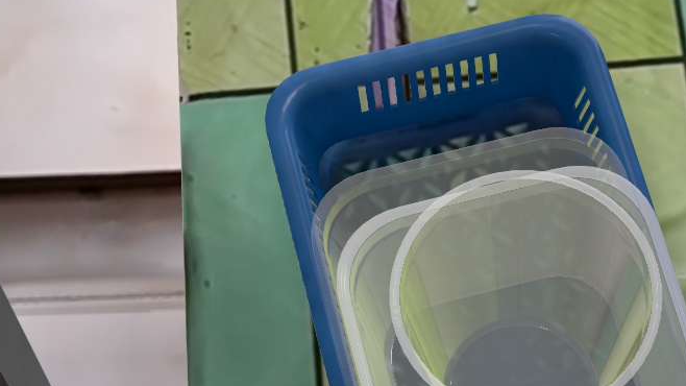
the point at (503, 46) z-depth:
41in
estimated 3D distance, the blue plastic basket @ (529, 92) to the clear round cup @ (536, 281):
5in
3D distance between the point at (364, 137) and the point at (414, 54):
2in
camera depth of the point at (364, 137):
43in
camera range to the blue plastic basket @ (529, 92):
43in
the clear round cup @ (536, 281) camera distance:
39in
direct distance the point at (414, 94)–the point at (503, 46):
2in
